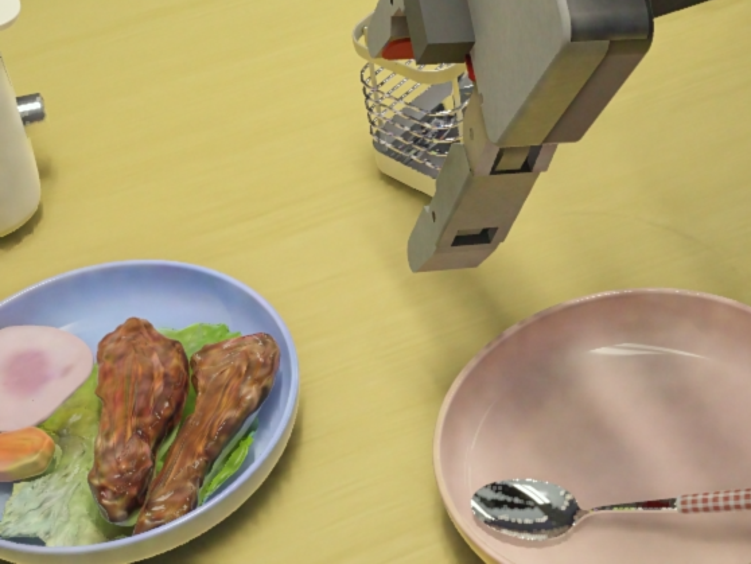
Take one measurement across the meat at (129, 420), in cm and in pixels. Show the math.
Real size ≈ 4.1 cm
Edges: (99, 419), (178, 424)
Size in the image = √((178 - 99)² + (424 - 419)²) = 79 px
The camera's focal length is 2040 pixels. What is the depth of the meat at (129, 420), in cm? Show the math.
Depth = focal length · real size / size in the image = 2040 · 4.1 / 79 = 105.9 cm
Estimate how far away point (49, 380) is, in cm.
112.1
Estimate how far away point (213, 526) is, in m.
1.051
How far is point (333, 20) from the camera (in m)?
1.371
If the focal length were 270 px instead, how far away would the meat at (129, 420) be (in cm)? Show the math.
Depth = focal length · real size / size in the image = 270 · 4.1 / 79 = 14.0 cm
